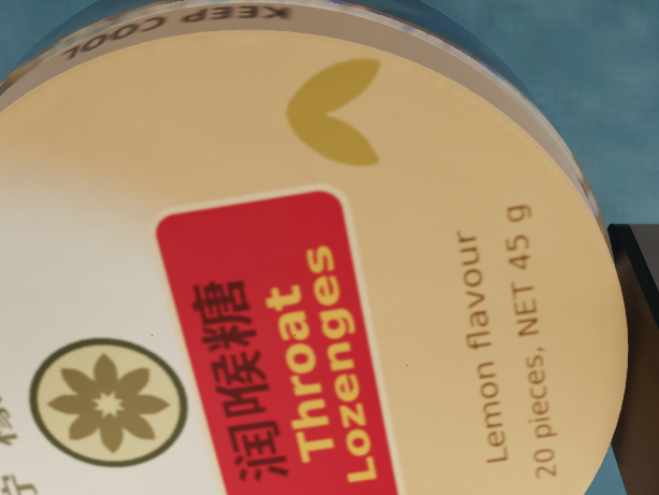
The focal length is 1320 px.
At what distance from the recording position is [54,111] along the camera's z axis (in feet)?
0.399

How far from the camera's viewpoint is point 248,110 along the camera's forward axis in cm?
12.1

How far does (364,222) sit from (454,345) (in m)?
0.017

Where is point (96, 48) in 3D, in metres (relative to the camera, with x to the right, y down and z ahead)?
(-0.022, -0.019, 0.123)

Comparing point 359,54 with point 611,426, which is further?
point 611,426

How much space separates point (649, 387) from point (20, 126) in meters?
0.065

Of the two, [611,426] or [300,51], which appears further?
[611,426]

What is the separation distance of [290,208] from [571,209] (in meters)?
0.027

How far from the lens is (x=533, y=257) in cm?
12.9

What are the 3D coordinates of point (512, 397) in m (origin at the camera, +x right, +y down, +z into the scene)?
(0.019, 0.016, 0.137)

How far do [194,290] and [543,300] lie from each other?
35 mm

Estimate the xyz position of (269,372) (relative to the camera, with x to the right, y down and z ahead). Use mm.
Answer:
(-6, 13, 136)

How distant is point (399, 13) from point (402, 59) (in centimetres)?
1.5

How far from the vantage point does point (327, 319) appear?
133 millimetres

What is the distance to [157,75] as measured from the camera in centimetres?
12.0

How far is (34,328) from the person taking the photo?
0.436 ft

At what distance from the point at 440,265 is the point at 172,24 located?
3.5 cm

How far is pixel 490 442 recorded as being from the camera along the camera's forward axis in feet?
0.460

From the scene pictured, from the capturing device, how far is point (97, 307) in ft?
0.432

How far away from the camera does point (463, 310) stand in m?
0.132

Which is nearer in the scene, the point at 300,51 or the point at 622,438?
the point at 300,51
